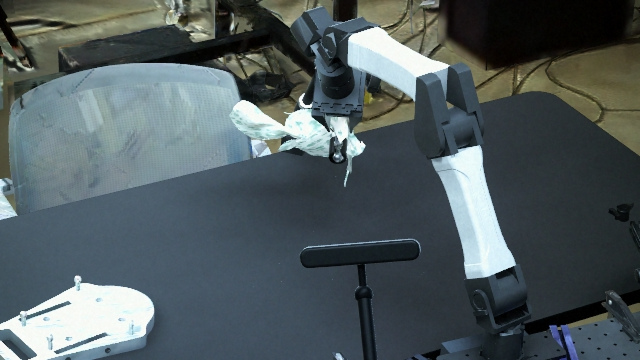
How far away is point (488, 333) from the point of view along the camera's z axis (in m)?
3.31

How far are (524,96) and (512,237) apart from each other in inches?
21.33

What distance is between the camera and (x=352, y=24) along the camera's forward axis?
342.0 centimetres

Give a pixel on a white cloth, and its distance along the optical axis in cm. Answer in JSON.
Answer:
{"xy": [260, 125], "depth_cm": 369.9}

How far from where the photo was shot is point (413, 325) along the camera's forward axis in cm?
351.6

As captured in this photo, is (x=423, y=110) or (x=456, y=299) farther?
(x=456, y=299)

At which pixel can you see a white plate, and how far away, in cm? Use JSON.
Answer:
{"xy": [90, 324], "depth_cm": 345.2}

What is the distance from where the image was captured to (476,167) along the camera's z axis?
327.8cm

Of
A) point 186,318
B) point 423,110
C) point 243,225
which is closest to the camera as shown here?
point 423,110

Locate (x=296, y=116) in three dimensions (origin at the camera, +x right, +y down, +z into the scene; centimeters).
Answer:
(-4.0, -10.9, 370.1)

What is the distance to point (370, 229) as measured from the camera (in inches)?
148.69

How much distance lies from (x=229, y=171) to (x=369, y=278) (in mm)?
433

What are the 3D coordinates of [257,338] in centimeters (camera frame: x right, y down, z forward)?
(-10.1, 25.6, 347.0)

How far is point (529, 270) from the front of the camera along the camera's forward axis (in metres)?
3.67

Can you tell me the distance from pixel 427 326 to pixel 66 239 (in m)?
0.66

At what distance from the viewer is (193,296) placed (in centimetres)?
357.2

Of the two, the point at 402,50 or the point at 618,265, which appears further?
the point at 618,265

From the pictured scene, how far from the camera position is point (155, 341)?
3454 millimetres

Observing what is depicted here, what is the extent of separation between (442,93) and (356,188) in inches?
26.76
